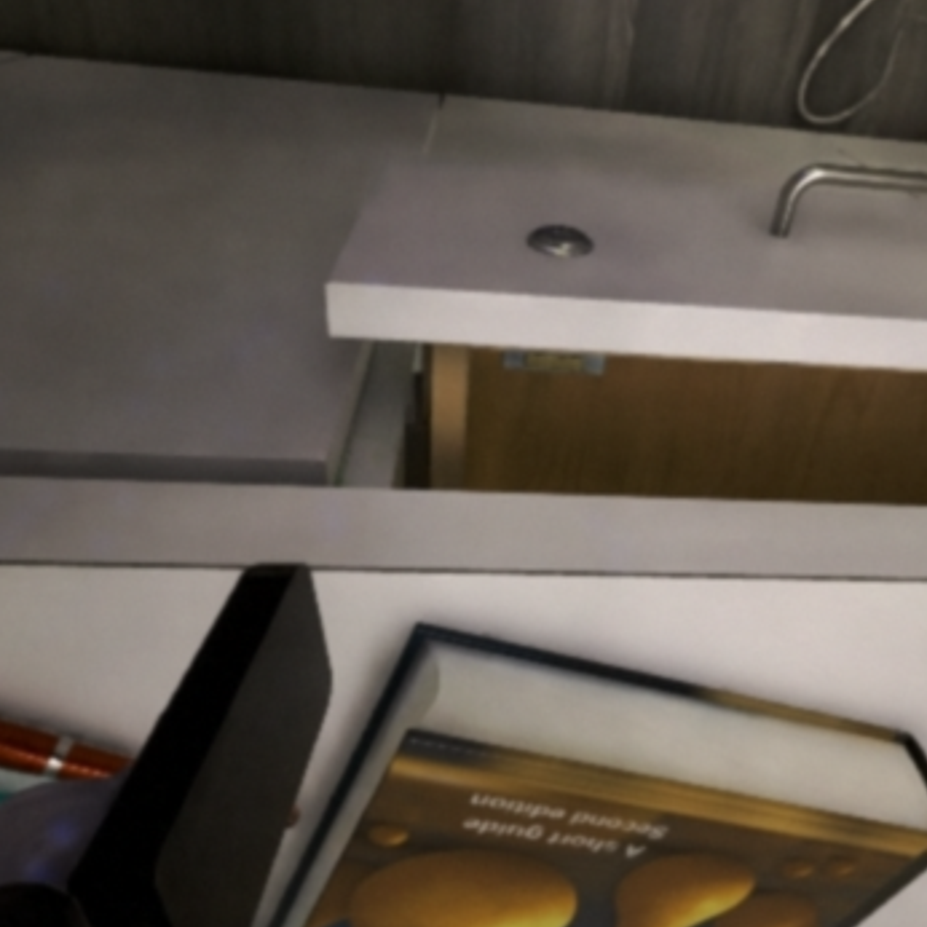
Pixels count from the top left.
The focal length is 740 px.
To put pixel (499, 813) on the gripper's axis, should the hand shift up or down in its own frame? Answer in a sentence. In gripper coordinates, the vertical direction toward pixel (499, 813) is down.
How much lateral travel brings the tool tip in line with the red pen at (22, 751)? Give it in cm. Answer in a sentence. The side-to-side move that centers the gripper on the red pen at (22, 751) is 18.0 centimetres to the left.
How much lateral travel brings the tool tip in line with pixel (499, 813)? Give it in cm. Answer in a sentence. The side-to-side move that centers the gripper on pixel (499, 813) is 3.0 centimetres to the left.
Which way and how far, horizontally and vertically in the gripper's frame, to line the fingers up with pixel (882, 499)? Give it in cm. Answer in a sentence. Aligning the claw with pixel (882, 499) in the gripper frame takes 17.6 centimetres to the right and 17.3 centimetres down.
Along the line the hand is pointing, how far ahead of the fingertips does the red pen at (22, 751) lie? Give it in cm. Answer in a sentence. Measured along the approach axis, the fingertips are short of the red pen at (22, 751) by 7.6 centimetres.
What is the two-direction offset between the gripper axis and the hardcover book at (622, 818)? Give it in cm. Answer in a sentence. To center the hardcover book at (622, 818) on the tool axis, the gripper moves 0.6 centimetres to the right and 14.3 centimetres down.
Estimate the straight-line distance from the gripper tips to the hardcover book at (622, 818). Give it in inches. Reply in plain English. Straight-line range from the fingertips to the hardcover book at (622, 818): 6.1 inches.
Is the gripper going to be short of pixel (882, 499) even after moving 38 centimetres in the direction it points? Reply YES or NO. NO
